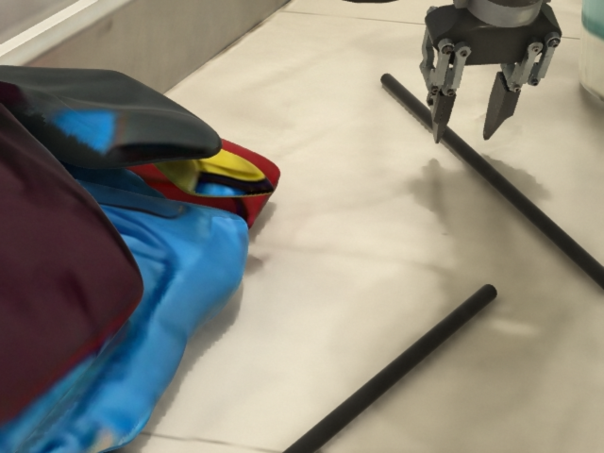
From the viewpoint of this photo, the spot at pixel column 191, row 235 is 1.096 metres away.
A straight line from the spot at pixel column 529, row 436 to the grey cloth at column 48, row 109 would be 0.350 metres long.
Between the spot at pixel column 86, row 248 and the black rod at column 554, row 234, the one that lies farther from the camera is the black rod at column 554, row 234.
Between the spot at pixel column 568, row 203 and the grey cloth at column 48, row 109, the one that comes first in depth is the grey cloth at column 48, row 109.
